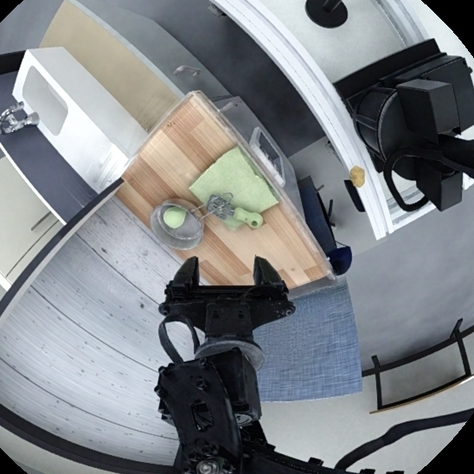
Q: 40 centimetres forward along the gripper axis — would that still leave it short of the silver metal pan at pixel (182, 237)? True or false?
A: False
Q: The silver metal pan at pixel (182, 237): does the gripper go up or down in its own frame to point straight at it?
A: To aim directly at the silver metal pan at pixel (182, 237), the end effector must shift, in its own frame, down.
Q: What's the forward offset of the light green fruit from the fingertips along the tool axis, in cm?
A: Along where the gripper points, the separation between its tips and the light green fruit is 14.3 centimetres.
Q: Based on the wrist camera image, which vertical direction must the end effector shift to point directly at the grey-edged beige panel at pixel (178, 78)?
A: Going by the hand-eye camera, the hand must shift toward the grey-edged beige panel at pixel (178, 78) up.
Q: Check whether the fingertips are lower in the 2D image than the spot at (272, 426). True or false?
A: False.
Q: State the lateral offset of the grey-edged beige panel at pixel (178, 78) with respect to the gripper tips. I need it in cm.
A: The off-center distance of the grey-edged beige panel at pixel (178, 78) from the gripper centerline is 8.8 centimetres to the left.
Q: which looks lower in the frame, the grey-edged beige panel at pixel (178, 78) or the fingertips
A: The fingertips are lower in the frame.
